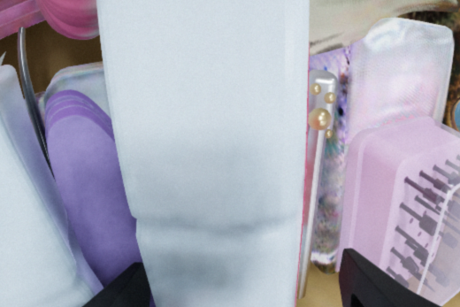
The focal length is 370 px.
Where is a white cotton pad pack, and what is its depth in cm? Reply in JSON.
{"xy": [233, 293], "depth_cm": 8.1}
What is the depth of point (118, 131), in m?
0.065
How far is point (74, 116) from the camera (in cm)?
8.4
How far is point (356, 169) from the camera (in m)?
0.154
